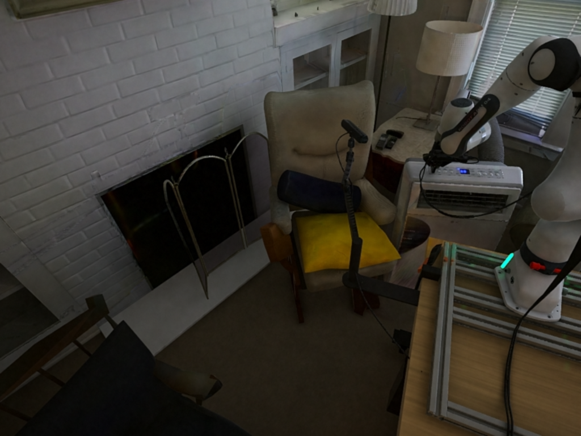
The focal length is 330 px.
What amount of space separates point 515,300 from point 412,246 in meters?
0.69

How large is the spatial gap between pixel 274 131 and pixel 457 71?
113.8cm

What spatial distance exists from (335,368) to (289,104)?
4.462 feet

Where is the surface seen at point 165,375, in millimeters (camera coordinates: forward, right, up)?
(1100, -420, -529)

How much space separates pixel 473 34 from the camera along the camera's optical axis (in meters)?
1.76

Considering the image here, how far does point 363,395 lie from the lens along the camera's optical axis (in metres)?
1.58

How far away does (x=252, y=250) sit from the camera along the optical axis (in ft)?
7.44

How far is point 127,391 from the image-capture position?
1048mm

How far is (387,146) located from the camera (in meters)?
2.08

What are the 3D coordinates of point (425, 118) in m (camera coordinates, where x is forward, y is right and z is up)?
(2.328, 0.962, 0.704)

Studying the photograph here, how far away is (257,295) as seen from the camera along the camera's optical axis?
6.628ft

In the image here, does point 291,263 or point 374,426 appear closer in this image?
point 374,426

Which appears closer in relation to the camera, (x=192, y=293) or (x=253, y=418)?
(x=253, y=418)

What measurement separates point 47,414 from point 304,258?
99.8 centimetres

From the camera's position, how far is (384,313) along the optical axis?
1.89 meters

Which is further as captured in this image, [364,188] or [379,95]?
[379,95]

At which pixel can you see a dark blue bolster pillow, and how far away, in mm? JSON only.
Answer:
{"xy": [297, 193], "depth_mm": 1640}

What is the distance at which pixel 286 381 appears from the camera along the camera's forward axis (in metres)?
1.64

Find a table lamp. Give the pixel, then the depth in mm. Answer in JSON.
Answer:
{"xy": [438, 40], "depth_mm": 1812}
